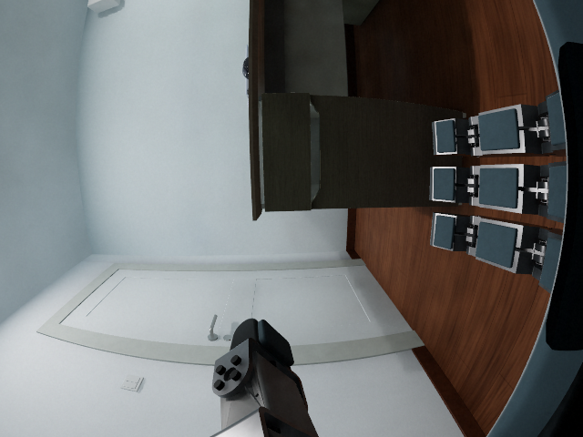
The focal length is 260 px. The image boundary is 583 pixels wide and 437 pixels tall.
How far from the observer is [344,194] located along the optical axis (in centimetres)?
75.3

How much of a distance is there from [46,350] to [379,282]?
2.071m

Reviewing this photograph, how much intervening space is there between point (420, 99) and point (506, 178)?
3.752 ft

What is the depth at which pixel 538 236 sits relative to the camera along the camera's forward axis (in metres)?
0.094

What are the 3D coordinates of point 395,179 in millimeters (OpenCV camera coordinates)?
(319, -118, 750)

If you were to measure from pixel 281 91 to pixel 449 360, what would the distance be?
1.385 m

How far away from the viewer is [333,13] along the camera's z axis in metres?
1.110

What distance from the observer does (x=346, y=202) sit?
75.9 cm

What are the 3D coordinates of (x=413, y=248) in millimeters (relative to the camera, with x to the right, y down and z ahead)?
(602, 147, 1194)

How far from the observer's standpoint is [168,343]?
3.481 ft

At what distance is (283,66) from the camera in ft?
3.586

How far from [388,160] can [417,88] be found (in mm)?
595

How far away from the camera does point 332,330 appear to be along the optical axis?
120.2 centimetres

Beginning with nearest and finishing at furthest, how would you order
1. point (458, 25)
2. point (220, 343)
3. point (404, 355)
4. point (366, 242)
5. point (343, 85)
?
point (458, 25), point (404, 355), point (220, 343), point (343, 85), point (366, 242)

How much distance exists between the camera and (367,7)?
4.241 ft

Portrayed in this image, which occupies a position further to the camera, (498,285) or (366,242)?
(366,242)

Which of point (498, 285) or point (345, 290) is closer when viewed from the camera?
point (498, 285)
